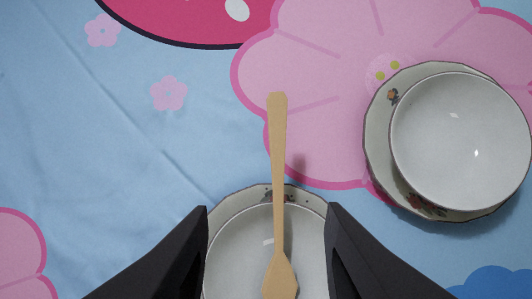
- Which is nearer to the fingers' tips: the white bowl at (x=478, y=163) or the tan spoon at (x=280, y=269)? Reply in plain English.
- From the fingertips, the nearer of the white bowl at (x=478, y=163) and the tan spoon at (x=280, y=269) is the tan spoon.
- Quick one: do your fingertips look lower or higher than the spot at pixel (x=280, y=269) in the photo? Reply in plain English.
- In the photo, the fingertips appear higher than the spot at pixel (x=280, y=269).
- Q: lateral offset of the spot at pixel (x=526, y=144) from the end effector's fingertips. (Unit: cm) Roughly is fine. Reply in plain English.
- The side offset from the fingertips to the spot at pixel (x=526, y=144) works out to 16 cm to the right.
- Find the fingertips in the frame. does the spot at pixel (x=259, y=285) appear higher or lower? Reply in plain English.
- In the frame, the spot at pixel (x=259, y=285) appears lower than the fingertips.
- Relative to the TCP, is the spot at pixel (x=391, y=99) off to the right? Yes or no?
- Yes
